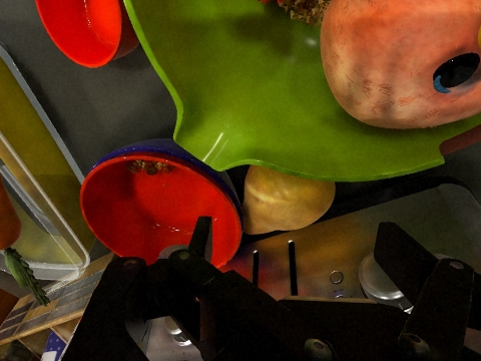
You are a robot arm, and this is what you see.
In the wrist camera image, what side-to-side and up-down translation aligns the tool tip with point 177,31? 6.0 centimetres left, 10.3 centimetres up
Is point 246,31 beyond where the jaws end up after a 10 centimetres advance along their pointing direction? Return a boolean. False
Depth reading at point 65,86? Roughly 25.1 centimetres
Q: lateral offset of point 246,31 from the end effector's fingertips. 2.4 centimetres left
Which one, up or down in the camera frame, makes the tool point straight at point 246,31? Up
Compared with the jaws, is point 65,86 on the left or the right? Left
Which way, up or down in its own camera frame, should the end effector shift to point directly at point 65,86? Up
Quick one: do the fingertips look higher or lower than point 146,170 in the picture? Lower
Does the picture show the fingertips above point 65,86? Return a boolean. False
